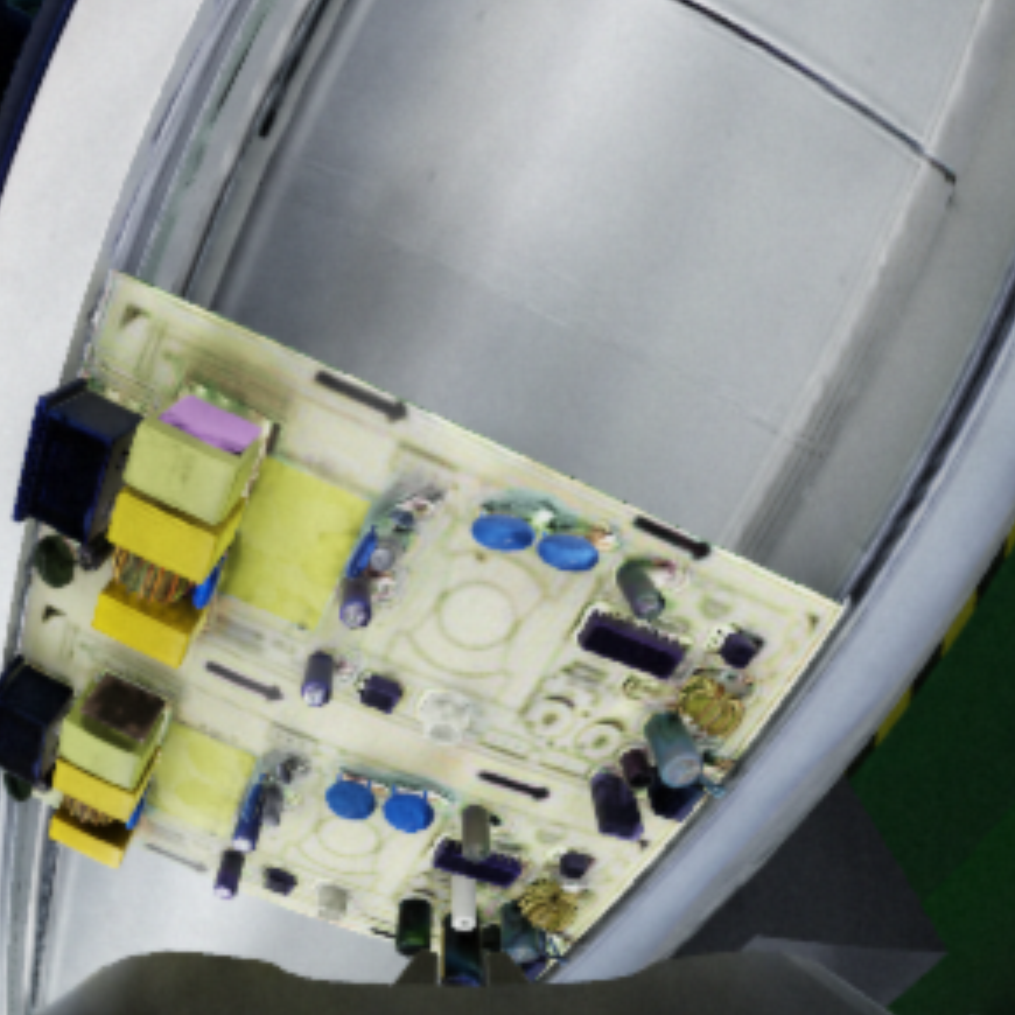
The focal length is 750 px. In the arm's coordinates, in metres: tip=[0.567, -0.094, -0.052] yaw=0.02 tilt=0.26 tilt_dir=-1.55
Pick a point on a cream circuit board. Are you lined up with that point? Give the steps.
Cream circuit board: at (488, 666)
Spot straight below the gripper: (462, 870)
Error right in the image ≈ 0.005 m
Error up in the image ≈ 0.052 m
Image right, in the arm's axes = (cos(yaw), sin(yaw)) = (cos(0.02), sin(0.02)) = (1.000, 0.020)
Image up, in the arm's axes = (-sin(yaw), cos(yaw)) = (-0.020, 1.000)
Move = error right × image right + error up × image up = 0.005 × (1.000, 0.020) + 0.052 × (-0.020, 1.000) = (0.004, 0.052) m
New position = tip + move = (0.567, -0.094) + (0.004, 0.052) = (0.571, -0.042) m
Length of the move = √(0.004² + 0.052²) = 0.052 m
Lined up (within 0.02 m)? 0.052 ≥ 0.02, so no
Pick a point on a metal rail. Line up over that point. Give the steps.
Metal rail: at (890, 561)
Spot straight below the gripper: (462, 870)
Error right in the image ≈ 0.080 m
Error up in the image ≈ 0.072 m
Image right, in the arm's axes = (cos(yaw), sin(yaw)) = (cos(0.02), sin(0.02)) = (1.000, 0.020)
Image up, in the arm's axes = (-sin(yaw), cos(yaw)) = (-0.020, 1.000)
Move = error right × image right + error up × image up = 0.080 × (1.000, 0.020) + 0.072 × (-0.020, 1.000) = (0.079, 0.074) m
New position = tip + move = (0.567, -0.094) + (0.079, 0.074) = (0.646, -0.020) m
Length of the move = √(0.079² + 0.074²) = 0.108 m
Already lined up (within 0.02 m)? 0.108 ≥ 0.02, so no
